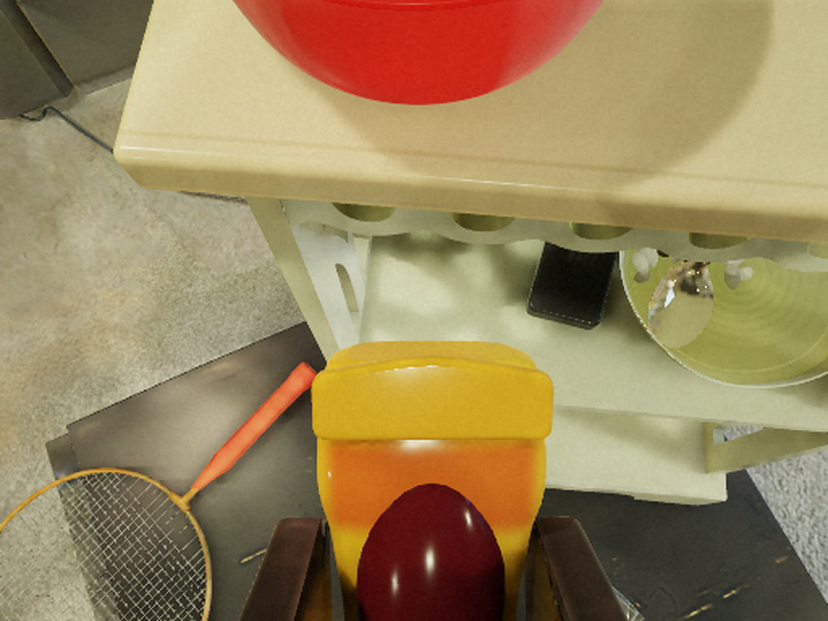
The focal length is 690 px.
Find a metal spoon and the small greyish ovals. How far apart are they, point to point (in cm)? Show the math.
Metal spoon: pixel (675, 308), depth ≈ 50.6 cm
Small greyish ovals: pixel (636, 259), depth ≈ 51.4 cm
Offset in the image plane ≈ 4.5 cm
Depth offset = 51.4 - 50.6 = 0.8 cm
Straight-line distance = √(offset in the image plane² + depth offset²) = √(4.5² + 0.8²) = 4.6 cm
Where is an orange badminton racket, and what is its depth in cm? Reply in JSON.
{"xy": [254, 430], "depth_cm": 86.1}
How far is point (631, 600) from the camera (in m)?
0.817
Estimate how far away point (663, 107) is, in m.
0.168
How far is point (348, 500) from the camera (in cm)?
8.3
